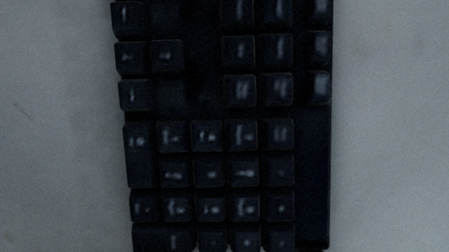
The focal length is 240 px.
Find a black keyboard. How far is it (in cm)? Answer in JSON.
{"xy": [256, 167], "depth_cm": 12.8}
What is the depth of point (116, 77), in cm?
14.9
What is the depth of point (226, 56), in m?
0.122
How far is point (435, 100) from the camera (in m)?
0.152
